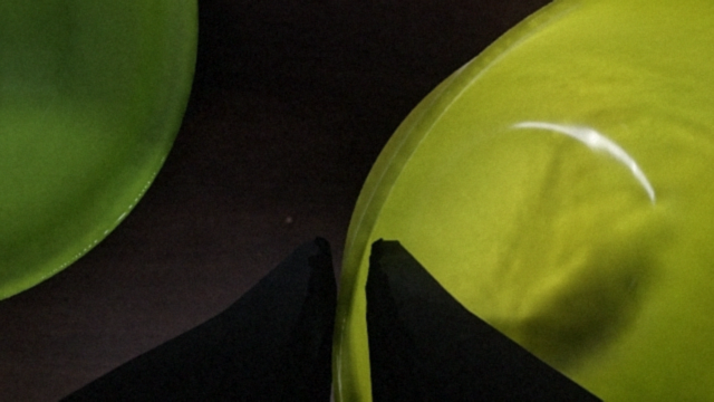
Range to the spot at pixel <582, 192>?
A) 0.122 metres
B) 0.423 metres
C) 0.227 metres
A

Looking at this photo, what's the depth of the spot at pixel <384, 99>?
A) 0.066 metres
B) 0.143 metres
B

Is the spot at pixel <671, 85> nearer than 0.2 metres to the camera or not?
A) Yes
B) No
A

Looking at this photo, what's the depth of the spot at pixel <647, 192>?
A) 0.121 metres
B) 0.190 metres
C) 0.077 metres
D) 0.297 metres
A

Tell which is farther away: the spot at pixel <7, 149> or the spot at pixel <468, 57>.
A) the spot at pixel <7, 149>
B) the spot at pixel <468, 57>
B

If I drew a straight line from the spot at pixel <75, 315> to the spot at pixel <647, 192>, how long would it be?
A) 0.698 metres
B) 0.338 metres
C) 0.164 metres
C

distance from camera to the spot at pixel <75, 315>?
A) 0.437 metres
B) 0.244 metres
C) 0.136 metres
C

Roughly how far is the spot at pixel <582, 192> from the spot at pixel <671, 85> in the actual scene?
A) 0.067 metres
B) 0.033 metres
B

